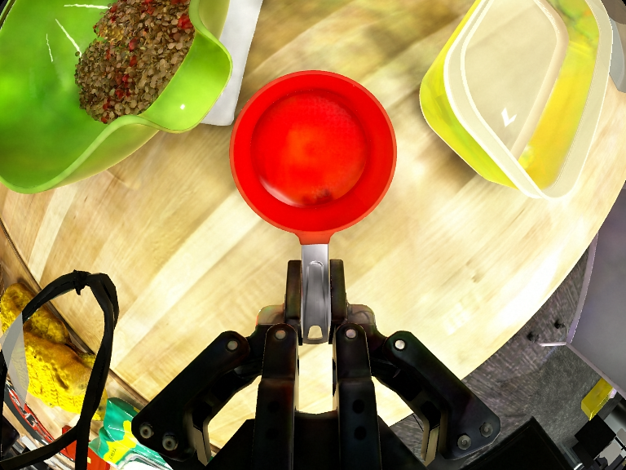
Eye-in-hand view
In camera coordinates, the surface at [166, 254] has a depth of 18 cm.
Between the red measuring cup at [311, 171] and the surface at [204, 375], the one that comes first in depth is the surface at [204, 375].
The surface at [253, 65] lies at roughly 15 cm from the camera.
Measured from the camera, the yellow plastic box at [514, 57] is 14 cm away.
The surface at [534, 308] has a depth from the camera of 21 cm.
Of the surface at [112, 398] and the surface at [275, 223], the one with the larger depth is the surface at [112, 398].
